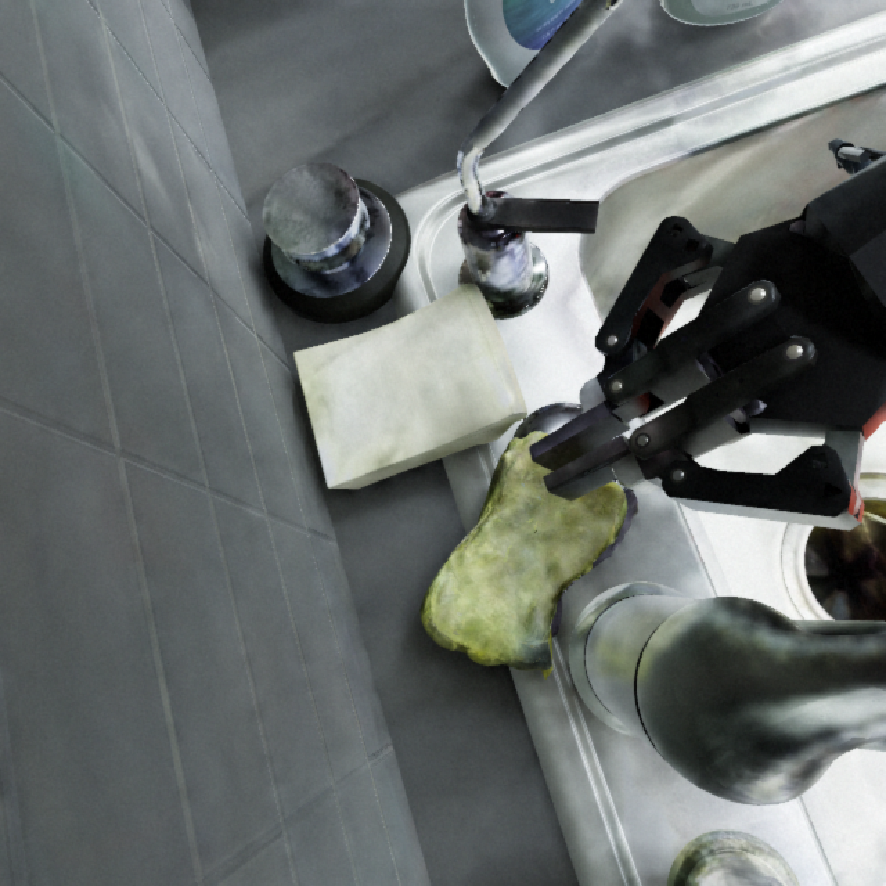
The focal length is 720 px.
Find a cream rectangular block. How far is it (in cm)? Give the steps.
Location: (422, 363)
Edges: (310, 422), (507, 352)
Span in the image = √((507 − 310)² + (422 − 352)²) = 209 px
Actual span ≈ 10.0 cm
Distance = focal length × actual span ÷ span in the image = 720 × 10.0 ÷ 209 = 34.4 cm
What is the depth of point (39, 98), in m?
0.198
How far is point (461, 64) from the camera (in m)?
0.419
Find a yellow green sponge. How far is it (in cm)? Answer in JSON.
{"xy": [515, 529], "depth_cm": 32.3}
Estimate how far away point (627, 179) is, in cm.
38.4
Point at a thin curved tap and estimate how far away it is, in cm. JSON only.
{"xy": [553, 53], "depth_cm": 22.2}
